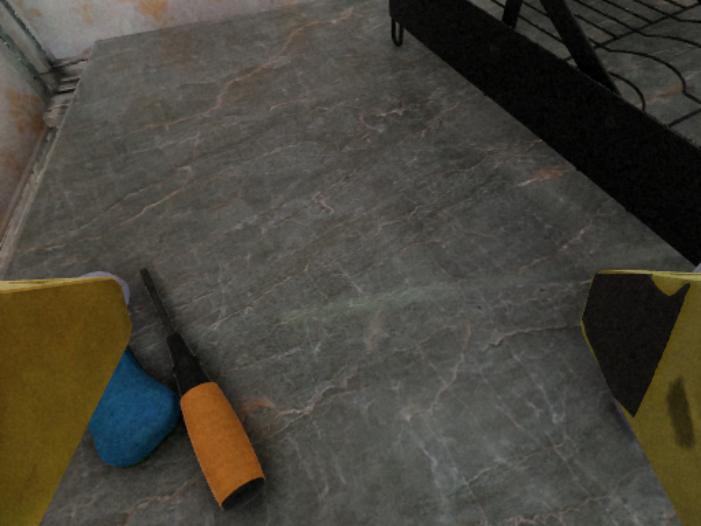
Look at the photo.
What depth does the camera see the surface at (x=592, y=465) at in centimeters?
roughly 17.2 cm
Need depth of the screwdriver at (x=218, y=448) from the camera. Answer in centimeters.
roughly 17.0 cm
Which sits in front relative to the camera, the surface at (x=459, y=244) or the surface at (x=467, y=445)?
the surface at (x=467, y=445)
